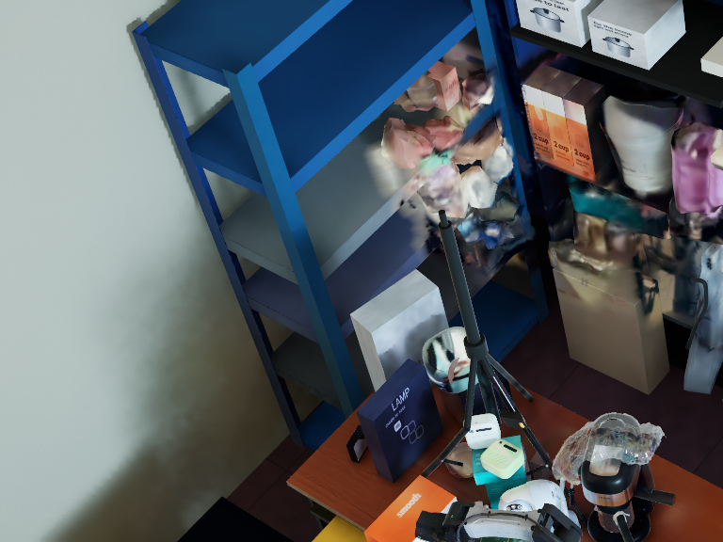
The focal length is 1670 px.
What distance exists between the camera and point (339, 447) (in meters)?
4.56

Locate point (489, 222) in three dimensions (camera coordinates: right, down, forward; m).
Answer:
(0.423, -0.161, 5.537)

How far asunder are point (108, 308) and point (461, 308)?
1.50 metres

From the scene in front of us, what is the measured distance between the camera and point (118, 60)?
471.9cm

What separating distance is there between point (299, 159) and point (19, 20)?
890 mm

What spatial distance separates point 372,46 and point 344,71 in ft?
0.43

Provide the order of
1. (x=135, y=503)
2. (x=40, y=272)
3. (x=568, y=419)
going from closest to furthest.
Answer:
(x=568, y=419) → (x=40, y=272) → (x=135, y=503)

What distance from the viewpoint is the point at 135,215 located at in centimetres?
499.2

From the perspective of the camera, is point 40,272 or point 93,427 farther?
point 93,427

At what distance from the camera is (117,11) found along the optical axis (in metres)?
4.65

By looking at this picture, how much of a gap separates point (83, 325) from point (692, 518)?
1.91 m

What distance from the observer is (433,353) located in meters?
4.35

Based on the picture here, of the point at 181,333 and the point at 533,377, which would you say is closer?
the point at 181,333

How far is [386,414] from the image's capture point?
14.057ft

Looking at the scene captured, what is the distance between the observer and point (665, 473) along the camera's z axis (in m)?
4.26

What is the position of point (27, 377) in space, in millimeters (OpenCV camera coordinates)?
(-979, 313, 4900)

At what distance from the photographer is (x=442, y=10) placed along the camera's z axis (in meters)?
5.14
